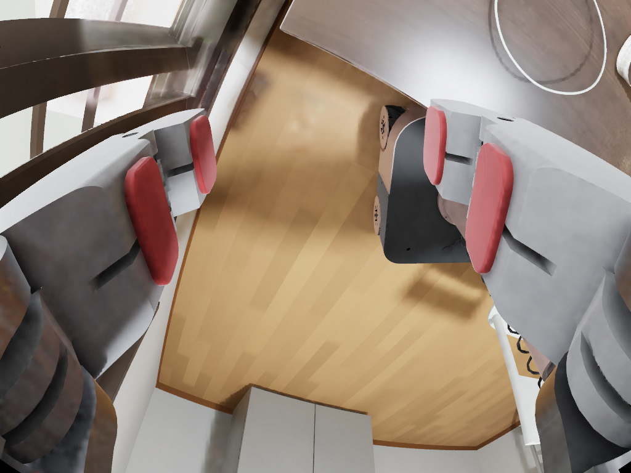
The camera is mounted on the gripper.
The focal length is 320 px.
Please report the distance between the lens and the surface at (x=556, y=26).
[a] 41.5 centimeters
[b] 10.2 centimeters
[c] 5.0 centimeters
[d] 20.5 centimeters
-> [d]
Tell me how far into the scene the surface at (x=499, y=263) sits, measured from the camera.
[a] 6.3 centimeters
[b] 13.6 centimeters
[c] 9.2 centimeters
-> [a]
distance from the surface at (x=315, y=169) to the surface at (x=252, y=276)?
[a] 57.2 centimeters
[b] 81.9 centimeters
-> [a]
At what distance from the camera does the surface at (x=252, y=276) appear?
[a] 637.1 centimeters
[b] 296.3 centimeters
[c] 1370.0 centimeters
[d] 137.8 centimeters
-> [d]
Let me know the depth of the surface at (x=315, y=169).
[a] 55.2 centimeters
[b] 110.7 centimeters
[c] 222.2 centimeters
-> [b]
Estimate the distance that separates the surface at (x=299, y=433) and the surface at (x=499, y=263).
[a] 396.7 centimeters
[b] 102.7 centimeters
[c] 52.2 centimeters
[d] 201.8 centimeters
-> [d]
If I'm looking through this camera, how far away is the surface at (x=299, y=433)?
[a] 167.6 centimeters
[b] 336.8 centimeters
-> [a]
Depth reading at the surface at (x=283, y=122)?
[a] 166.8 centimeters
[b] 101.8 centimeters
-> [b]
